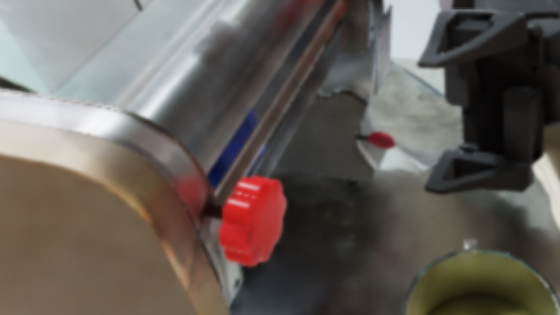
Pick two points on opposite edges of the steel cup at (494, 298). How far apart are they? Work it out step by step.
Physical span ≈ 13.0 cm
Opposite edges: (403, 298), (559, 298)
Span in pixels = 559 - 403 = 156 px
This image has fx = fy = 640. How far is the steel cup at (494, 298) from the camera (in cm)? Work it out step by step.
Distance = focal length * physical span / span in pixels = 640 * 13.0 / 156 = 53.3 cm
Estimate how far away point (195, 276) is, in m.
0.344
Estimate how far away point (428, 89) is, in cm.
85.4
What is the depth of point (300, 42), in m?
0.604
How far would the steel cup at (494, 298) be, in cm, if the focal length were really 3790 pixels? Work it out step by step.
Distance = focal length * physical span / span in pixels = 3790 * 13.0 / 156 = 315.8 cm
